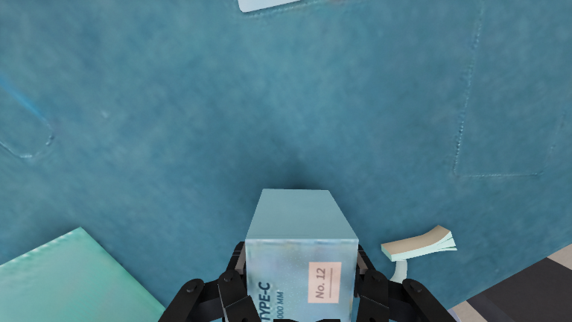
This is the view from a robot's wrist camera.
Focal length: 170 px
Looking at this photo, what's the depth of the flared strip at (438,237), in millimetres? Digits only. 209
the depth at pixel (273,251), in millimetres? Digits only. 105
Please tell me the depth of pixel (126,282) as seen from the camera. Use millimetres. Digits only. 230
